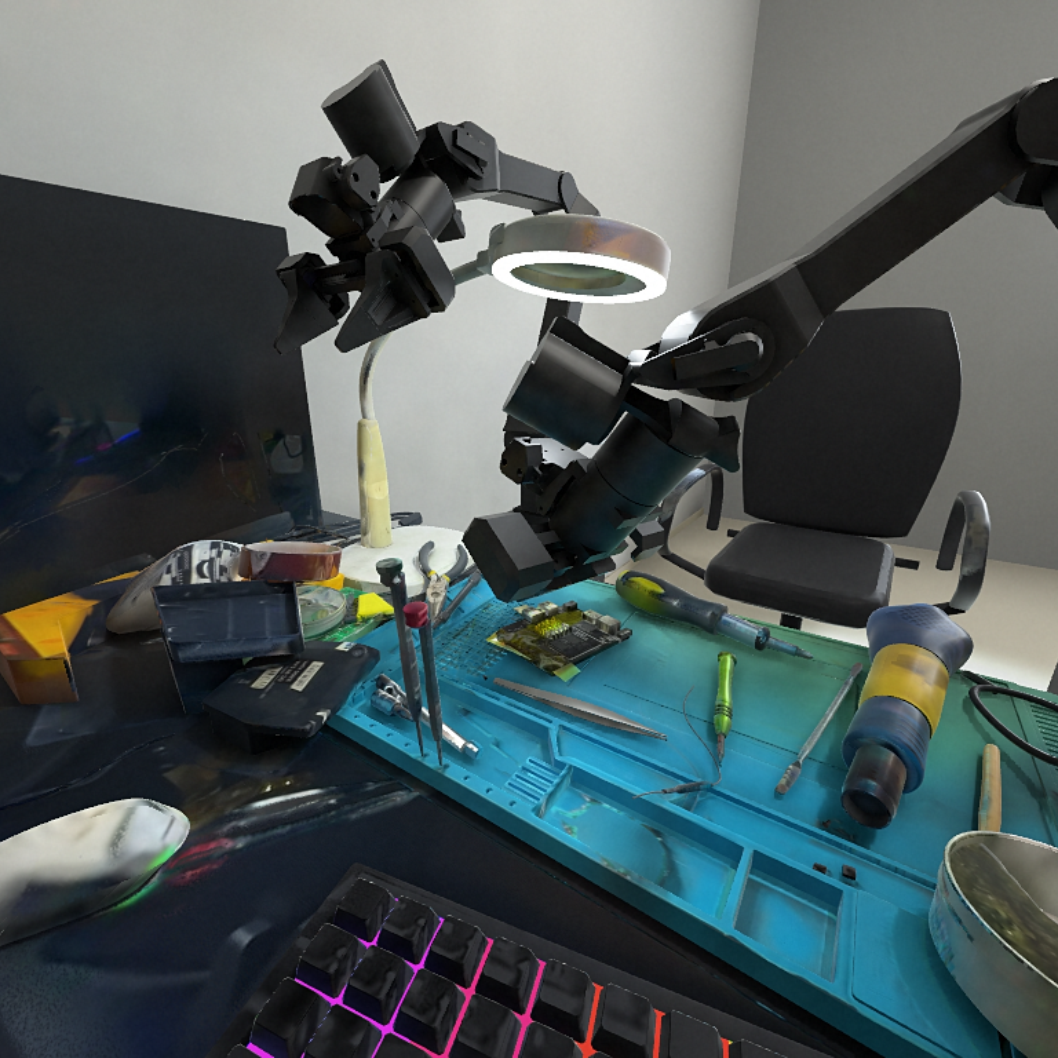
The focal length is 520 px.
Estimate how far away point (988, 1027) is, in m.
0.171
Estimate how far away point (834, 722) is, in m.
0.329
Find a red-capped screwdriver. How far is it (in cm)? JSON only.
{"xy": [416, 621], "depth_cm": 25.0}
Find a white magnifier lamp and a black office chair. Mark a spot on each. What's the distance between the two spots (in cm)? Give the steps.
White magnifier lamp: pixel (528, 250), depth: about 34.1 cm
Black office chair: pixel (894, 376), depth: about 124.3 cm
Gap in the image plane: about 97.2 cm
Depth gap = 124.3 - 34.1 = 90.2 cm
Distance = sqrt(gap in the image plane^2 + depth gap^2) = sqrt(97.2^2 + 90.2^2) = 132.6 cm
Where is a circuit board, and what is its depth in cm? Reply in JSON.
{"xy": [569, 641], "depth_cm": 42.0}
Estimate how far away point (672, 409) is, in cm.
33.2
